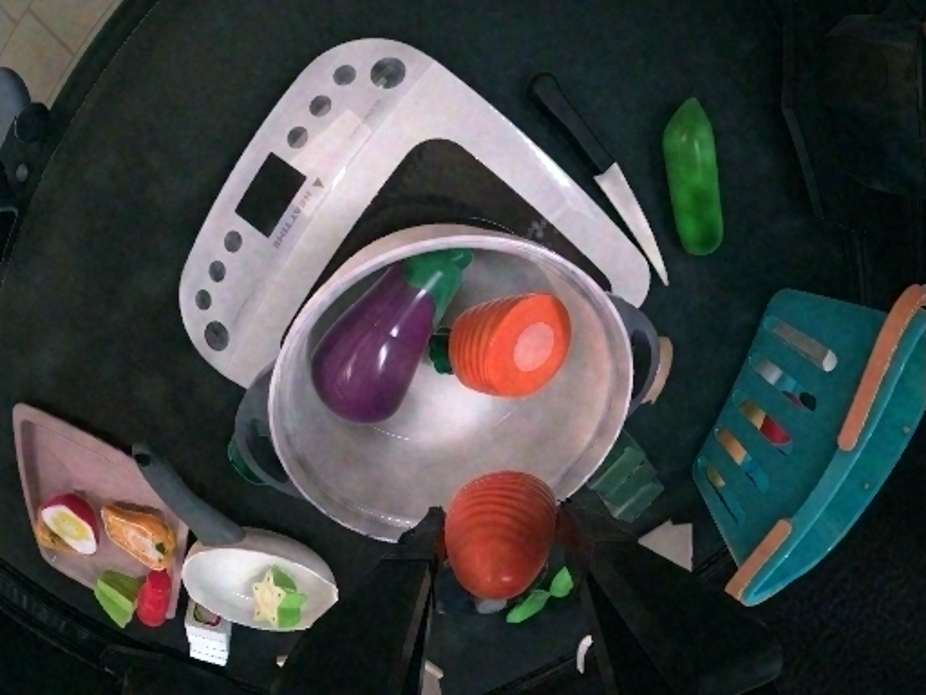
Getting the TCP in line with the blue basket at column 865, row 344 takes 22 centimeters to the right and 3 centimeters up.
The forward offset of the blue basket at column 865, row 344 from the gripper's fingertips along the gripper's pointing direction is 6 centimeters.
